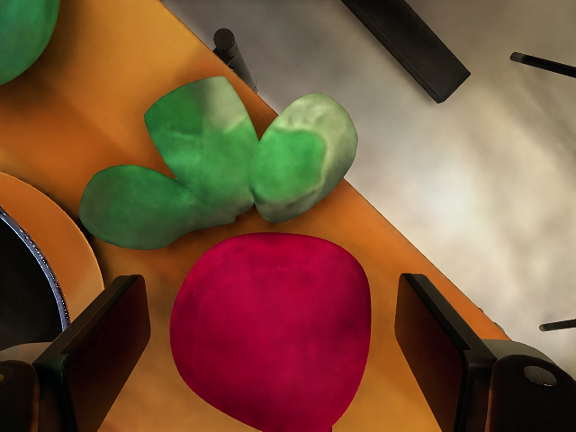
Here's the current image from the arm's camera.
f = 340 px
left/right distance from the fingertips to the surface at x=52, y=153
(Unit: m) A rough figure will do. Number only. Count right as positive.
-0.08
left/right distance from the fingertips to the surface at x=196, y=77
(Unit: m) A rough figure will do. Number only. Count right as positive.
-0.03
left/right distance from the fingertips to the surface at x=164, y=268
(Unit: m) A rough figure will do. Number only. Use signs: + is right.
-0.04
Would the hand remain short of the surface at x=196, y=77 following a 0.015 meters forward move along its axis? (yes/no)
yes
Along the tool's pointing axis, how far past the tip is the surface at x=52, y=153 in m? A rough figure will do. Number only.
0.03
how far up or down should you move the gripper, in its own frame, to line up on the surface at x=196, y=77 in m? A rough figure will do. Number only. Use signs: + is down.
-0.07
